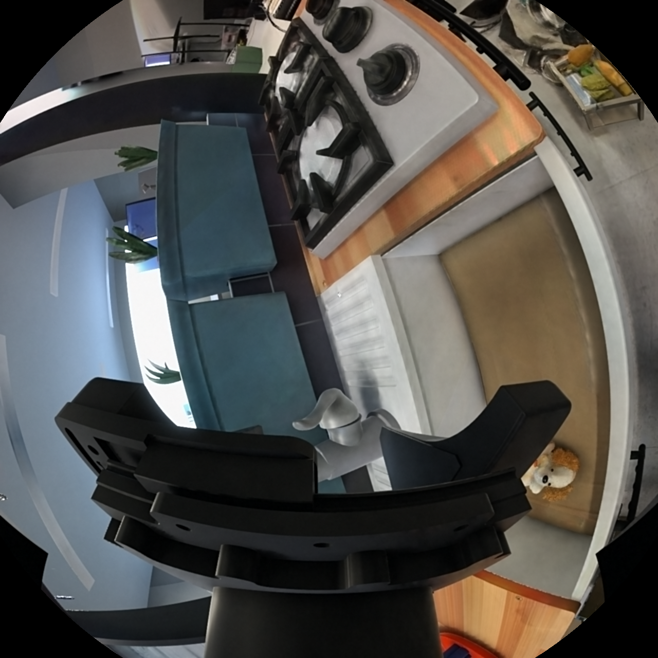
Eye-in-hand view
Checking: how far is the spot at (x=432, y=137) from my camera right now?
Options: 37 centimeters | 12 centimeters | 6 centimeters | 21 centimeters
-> 12 centimeters
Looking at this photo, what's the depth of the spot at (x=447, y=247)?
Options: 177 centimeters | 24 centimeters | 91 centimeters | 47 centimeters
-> 24 centimeters
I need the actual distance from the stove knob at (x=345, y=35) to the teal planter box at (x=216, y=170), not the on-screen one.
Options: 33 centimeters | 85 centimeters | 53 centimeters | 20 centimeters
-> 20 centimeters
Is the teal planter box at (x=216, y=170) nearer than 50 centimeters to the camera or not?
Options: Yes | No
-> Yes
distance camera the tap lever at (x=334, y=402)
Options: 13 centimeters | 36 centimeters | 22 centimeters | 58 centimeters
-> 22 centimeters
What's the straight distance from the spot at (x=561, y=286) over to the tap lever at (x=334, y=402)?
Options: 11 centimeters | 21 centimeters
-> 21 centimeters
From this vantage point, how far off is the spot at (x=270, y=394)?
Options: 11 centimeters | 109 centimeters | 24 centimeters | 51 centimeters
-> 24 centimeters
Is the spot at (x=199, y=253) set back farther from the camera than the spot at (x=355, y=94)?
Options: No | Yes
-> Yes
